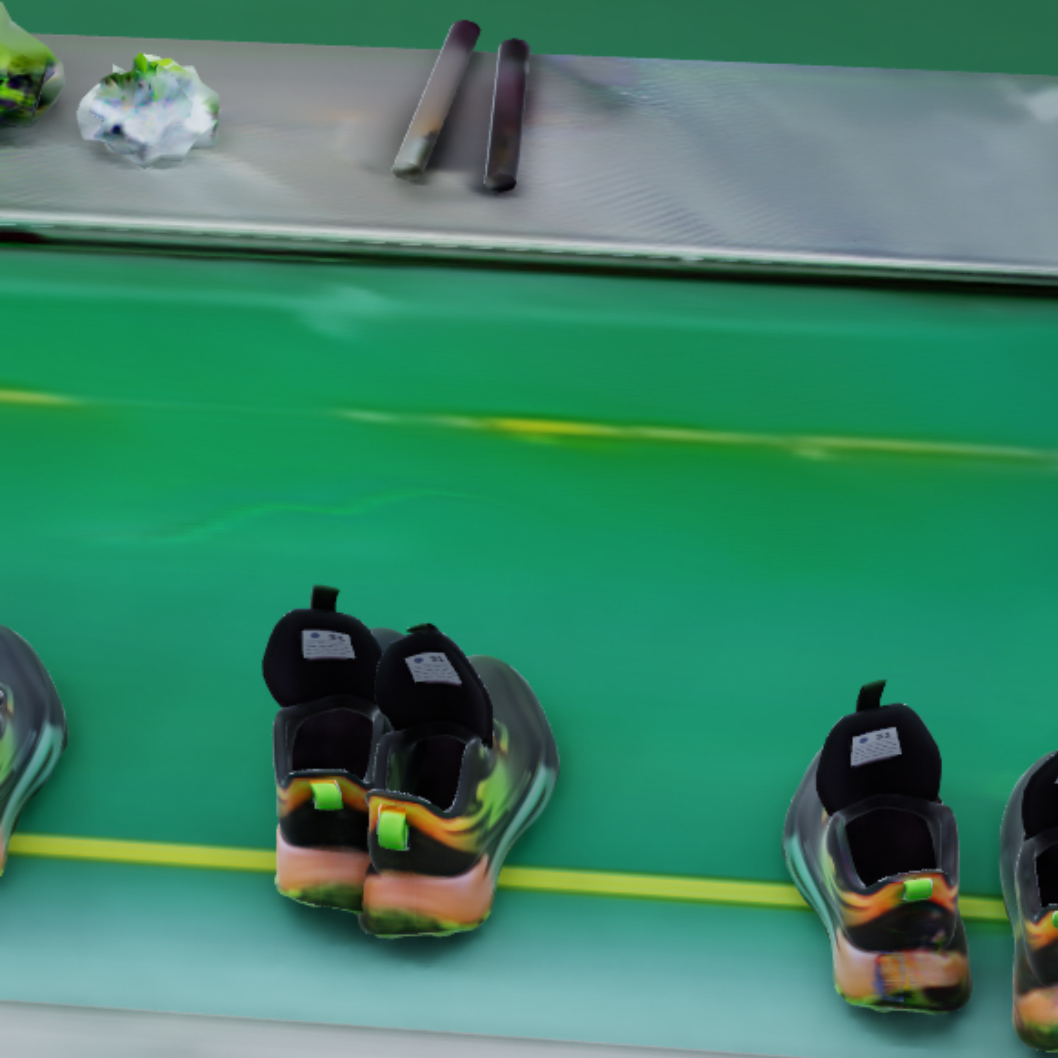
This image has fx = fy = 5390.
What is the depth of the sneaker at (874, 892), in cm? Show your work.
Real span ≈ 18.9 cm
Endpoints: (856, 700), (886, 1012)
Apparent span = √((886 − 856)² + (1012 − 700)²) = 313 px
Depth = focal length × real span ÷ apparent span = 5390 × 18.9 ÷ 313 = 325.5 cm
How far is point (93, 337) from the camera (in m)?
3.846
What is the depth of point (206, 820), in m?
3.443
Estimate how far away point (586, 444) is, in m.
3.725
